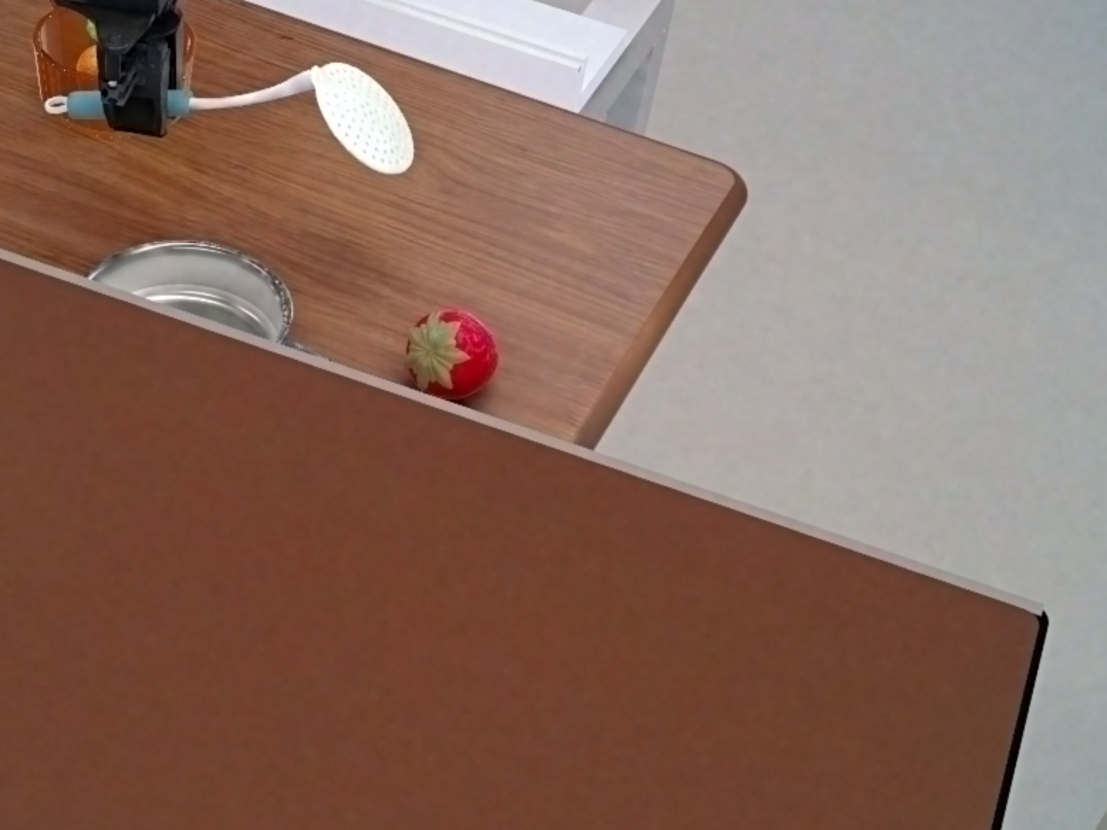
1. For a 27 millimetres opening, is the red strawberry at <456, 367> narrow enough? Reply YES or NO.
NO.
2. Where along the depth axis is the red strawberry at <456, 367>, counting from the camera, in millimetres?
763
3. Checking: how far is the white skimmer at <378, 134> from my camera right now, in millimetres?
792
